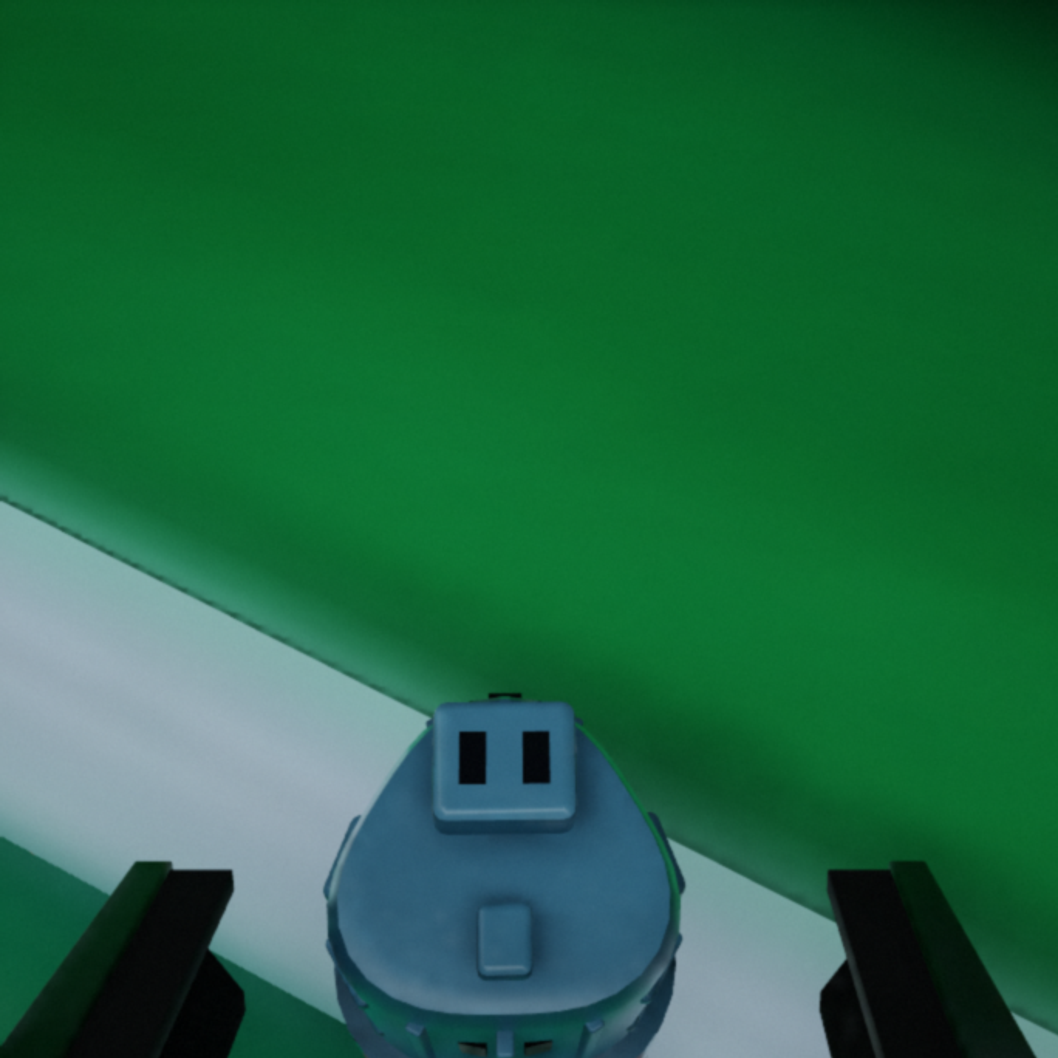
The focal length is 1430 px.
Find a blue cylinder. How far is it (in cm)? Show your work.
Location: (520, 978)
Edges: (326, 907), (680, 907)
Size in pixels = 680 - 326 = 354 px
Actual size: about 3.6 cm
Depth = focal length * actual size / size in pixels = 1430 * 3.6 / 354 = 14.5 cm
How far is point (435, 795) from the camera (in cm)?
14.5
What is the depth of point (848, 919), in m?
0.162
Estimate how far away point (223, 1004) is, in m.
0.173
